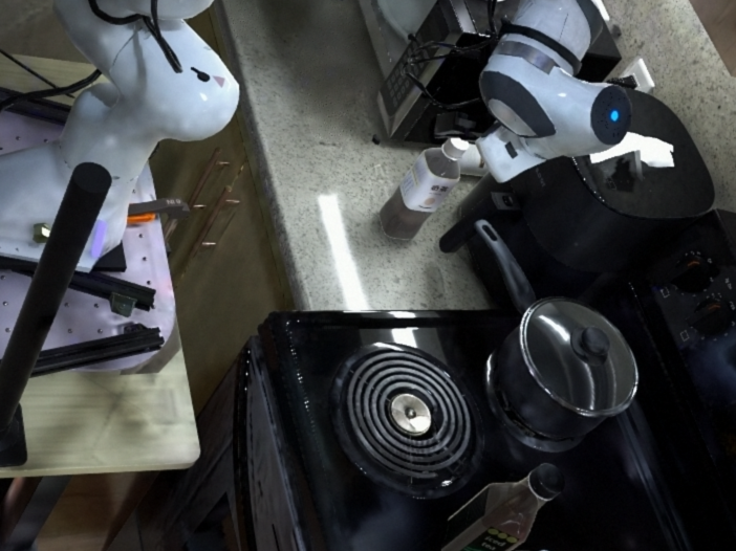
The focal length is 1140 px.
Tell me how far into the scene the surface at column 355, row 259 sits, measured from the camera. (in metres) Answer in a sentence.
Looking through the camera, the surface at column 355, row 259 is about 1.75 m away.
How far away does the surface at column 641, row 85 sit from the point where this was shot? (in metres) Answer in a sentence.
Along the camera's viewing axis, the surface at column 641, row 85 is 1.91 m out.
So how far away from us is the surface at column 605, row 532 in this picture? (in metres) Answer in a sentence.
The depth of the surface at column 605, row 532 is 1.59 m.
distance from the pot at column 542, row 415 to the brown bottle at column 484, row 524? (in metres) Answer in a sentence.
As the crow flies, the pot at column 542, row 415 to the brown bottle at column 484, row 524 is 0.27 m.
how far is the surface at column 591, row 410 from the surface at column 641, row 85 in real life
(in metres) Answer in a sentence.
The surface at column 641, row 85 and the surface at column 591, row 410 sit about 0.63 m from each other.
